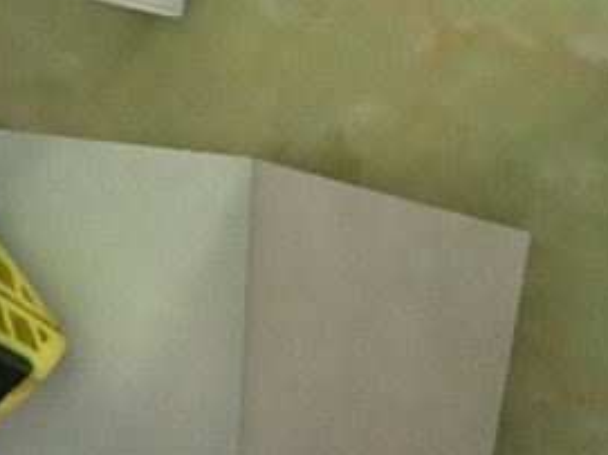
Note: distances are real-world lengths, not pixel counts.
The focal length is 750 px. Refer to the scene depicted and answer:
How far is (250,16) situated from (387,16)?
0.035 metres

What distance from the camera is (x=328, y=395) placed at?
19.6 centimetres

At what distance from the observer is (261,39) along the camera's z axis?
199 mm

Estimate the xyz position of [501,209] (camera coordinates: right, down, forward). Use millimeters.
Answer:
(53, -5, 199)

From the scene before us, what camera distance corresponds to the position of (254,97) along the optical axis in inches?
8.01

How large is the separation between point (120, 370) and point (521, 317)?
0.119 metres

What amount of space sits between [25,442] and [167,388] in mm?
52

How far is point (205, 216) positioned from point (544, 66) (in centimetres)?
9.8

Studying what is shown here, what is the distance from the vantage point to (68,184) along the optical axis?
0.710 ft

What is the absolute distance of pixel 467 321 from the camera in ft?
0.529

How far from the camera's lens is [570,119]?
0.625ft

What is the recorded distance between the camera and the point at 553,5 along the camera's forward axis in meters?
0.185

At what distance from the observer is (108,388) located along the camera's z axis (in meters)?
0.230

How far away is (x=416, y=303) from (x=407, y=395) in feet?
0.077

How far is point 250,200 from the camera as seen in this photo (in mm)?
208

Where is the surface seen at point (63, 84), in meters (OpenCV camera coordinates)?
(-0.063, -0.038, 0.212)

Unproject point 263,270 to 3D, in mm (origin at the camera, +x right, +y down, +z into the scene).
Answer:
(-11, 12, 208)
